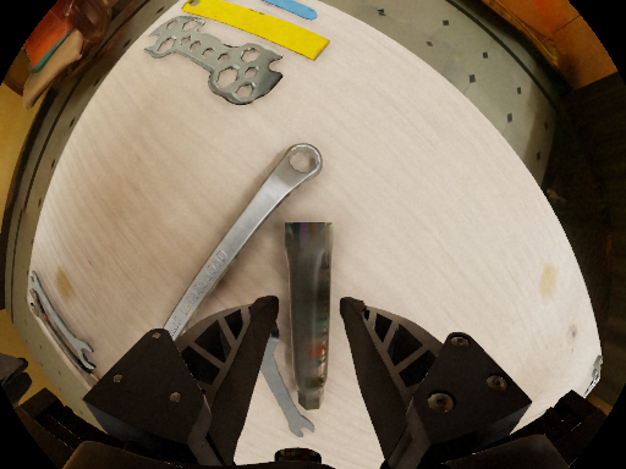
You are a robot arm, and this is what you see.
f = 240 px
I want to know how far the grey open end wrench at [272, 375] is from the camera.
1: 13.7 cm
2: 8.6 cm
1: 13.7 cm
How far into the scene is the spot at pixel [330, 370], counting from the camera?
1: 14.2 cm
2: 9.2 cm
1: 14.2 cm
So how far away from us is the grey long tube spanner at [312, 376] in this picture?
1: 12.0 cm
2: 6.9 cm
1: 12.0 cm
